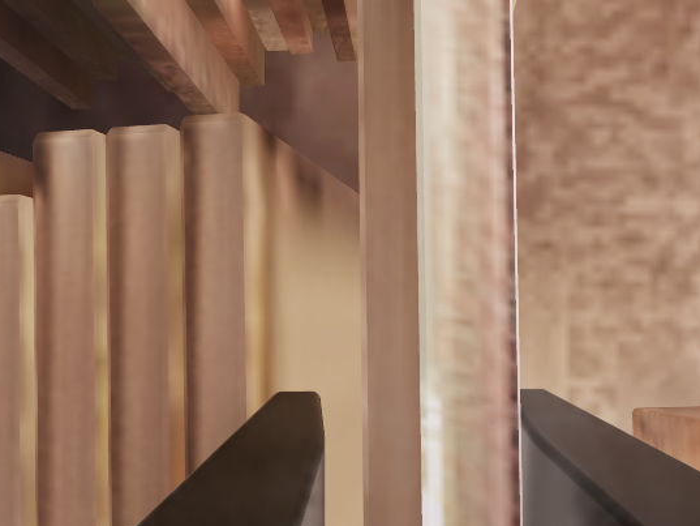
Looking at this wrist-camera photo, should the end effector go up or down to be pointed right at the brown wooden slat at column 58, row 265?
Up.
